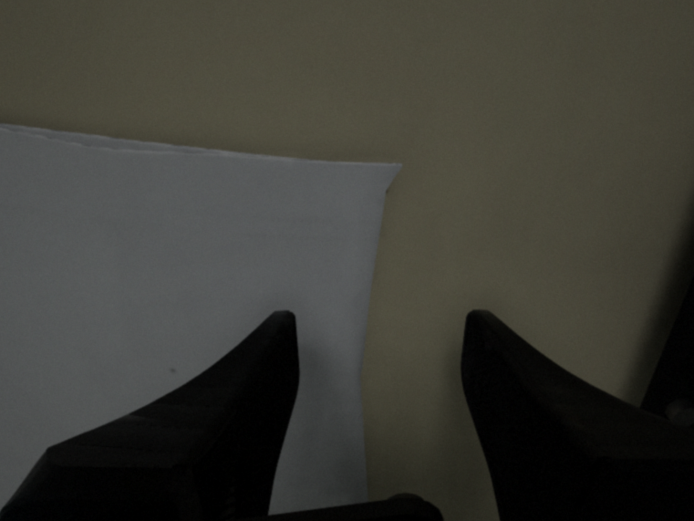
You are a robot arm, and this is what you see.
Camera-to-pixel (295,389) range? Measure in cm. Digits only.
12.3
what is distance between pixel (49,119) and pixel (287,213)
Measure in cm. Digits only.
7.0
Depth of pixel (423,216) from the viewer? Measure in cm. Digits only.
13.4
Is pixel (623,366) nearer than 8 cm to the camera or not?
no
Distance, pixel (423,216) to pixel (630,291)? Measure in cm. Digits only.
7.9
